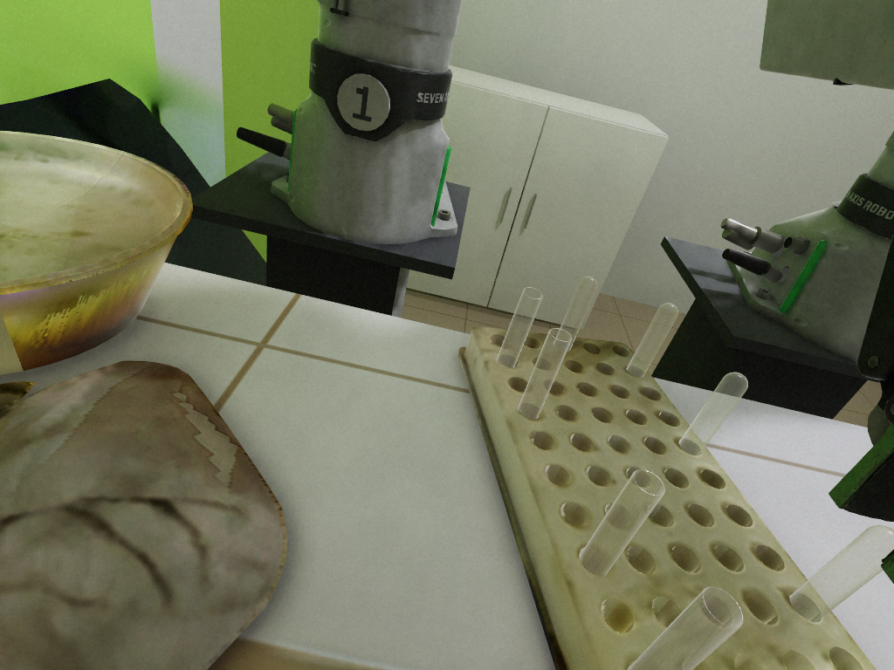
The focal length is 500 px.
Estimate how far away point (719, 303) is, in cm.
50.3
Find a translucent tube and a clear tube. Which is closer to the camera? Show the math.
Translucent tube: at (828, 592), depth ≈ 18.8 cm
Clear tube: at (536, 383), depth ≈ 24.5 cm
Compare the depths: 18.8 < 24.5
Answer: translucent tube
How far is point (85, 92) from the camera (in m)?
0.666
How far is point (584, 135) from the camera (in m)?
1.807
